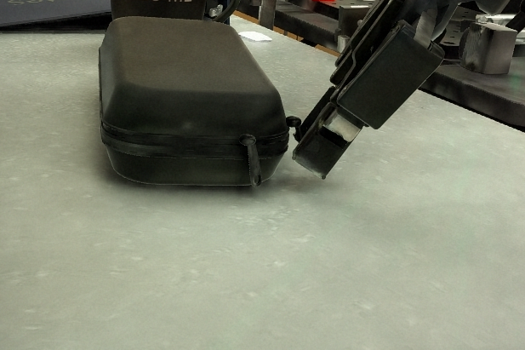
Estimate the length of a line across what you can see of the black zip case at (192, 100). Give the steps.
Actual span ≈ 10.7 cm
Opposite edges: (99, 99), (282, 102)
Apparent span = sqrt((282 - 99)^2 + (102 - 99)^2) = 183 px
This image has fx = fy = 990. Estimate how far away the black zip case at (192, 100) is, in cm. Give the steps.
Depth = focal length * actual span / apparent span = 990 * 10.7 / 183 = 57.9 cm
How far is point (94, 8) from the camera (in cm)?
95.1
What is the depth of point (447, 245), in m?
0.51
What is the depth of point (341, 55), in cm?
59.9
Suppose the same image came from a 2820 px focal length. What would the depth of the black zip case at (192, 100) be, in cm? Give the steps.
Depth = focal length * actual span / apparent span = 2820 * 10.7 / 183 = 164.9 cm
